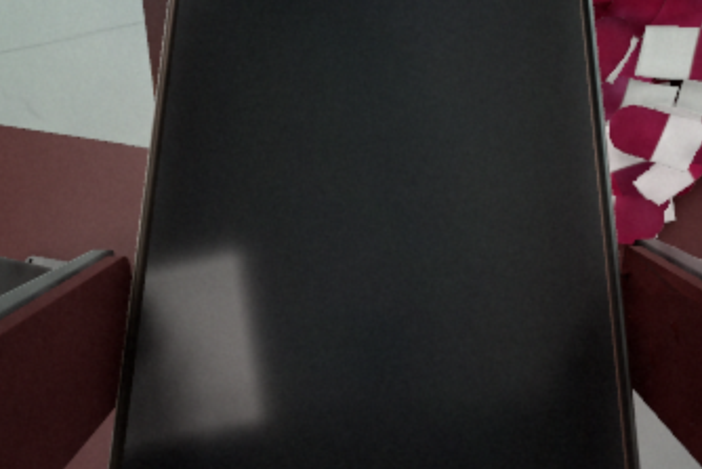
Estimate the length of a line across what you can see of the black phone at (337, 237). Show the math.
Physical size ≈ 7.8 cm
Opposite edges: (138, 237), (615, 237)
Size in pixels = 615 − 138 = 477 px
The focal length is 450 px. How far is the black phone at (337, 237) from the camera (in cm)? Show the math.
Depth = focal length × physical size / size in pixels = 450 × 7.8 / 477 = 7.4 cm
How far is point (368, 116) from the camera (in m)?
0.08
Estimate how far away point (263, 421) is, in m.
0.07
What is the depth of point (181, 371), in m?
0.07
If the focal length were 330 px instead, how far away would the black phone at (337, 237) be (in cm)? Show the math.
Depth = focal length × physical size / size in pixels = 330 × 7.8 / 477 = 5.4 cm
